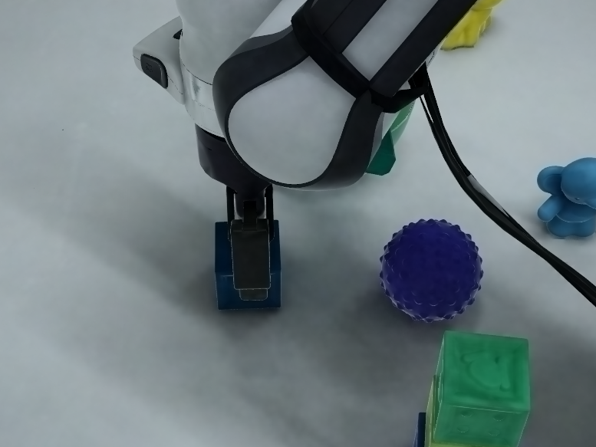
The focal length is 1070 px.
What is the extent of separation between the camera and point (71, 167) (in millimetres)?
1013

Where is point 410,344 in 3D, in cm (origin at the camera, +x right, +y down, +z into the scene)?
(9.3, 10.0, 88.7)

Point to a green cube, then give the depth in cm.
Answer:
(470, 363), 68.9 cm

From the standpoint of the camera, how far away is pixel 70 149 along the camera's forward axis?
3.375ft

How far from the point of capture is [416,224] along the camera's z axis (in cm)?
87.0

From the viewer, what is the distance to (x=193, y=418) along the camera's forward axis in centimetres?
84.2

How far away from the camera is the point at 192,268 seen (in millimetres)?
936

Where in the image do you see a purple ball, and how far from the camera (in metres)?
[436,277], 0.840 metres

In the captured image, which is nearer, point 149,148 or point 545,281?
point 545,281

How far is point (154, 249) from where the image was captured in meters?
0.950

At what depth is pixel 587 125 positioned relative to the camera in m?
1.053

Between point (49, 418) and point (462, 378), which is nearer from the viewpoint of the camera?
point (462, 378)

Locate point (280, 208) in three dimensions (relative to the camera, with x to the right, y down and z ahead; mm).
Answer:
(-16, -13, 981)

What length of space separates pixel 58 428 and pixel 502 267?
40.0 cm

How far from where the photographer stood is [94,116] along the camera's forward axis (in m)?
1.058

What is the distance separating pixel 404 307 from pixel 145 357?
21.6cm

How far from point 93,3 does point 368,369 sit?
0.549 m

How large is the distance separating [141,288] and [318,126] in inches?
16.03

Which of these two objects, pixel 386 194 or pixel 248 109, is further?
pixel 386 194
